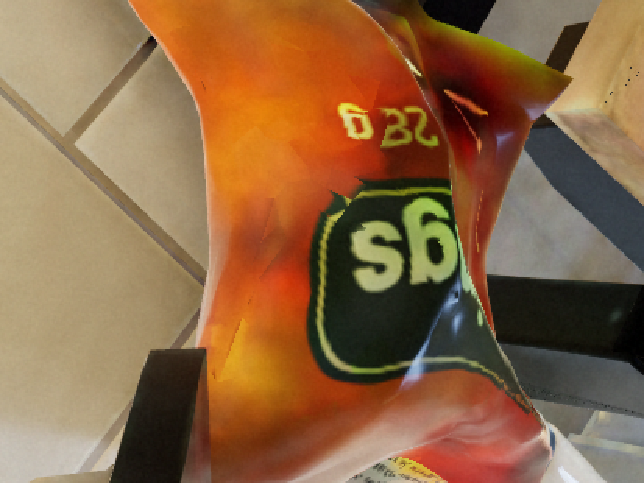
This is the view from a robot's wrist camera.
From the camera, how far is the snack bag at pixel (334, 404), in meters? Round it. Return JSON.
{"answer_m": 0.21}
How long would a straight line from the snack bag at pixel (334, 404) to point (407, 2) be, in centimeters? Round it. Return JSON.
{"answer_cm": 11}
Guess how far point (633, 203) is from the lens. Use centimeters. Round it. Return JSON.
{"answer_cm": 57}
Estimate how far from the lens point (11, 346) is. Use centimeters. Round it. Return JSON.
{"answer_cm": 26}
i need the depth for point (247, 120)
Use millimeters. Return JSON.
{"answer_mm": 236}
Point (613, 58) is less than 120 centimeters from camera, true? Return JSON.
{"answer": true}
